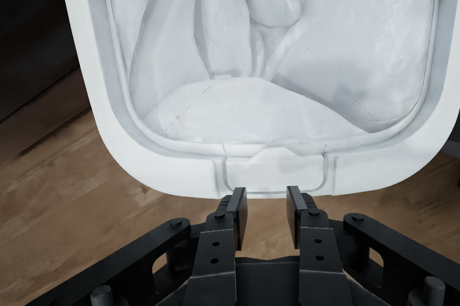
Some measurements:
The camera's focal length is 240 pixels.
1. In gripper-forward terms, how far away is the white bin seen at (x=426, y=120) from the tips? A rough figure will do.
Looks like 5 centimeters.
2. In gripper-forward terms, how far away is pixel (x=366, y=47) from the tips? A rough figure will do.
Looks like 10 centimeters.
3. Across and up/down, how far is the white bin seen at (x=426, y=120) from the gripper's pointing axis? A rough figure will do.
It's 13 centimeters right and 5 centimeters up in the gripper's frame.
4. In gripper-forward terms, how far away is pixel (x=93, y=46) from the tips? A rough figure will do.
Looks like 6 centimeters.
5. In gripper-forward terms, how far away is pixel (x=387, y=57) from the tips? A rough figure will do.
Looks like 8 centimeters.
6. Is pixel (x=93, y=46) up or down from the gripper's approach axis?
For pointing at pixel (x=93, y=46), the required vertical shift in gripper coordinates is up.
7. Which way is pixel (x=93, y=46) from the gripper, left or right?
Pretty sure it's left.
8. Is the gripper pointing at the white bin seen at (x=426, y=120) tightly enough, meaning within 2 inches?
no
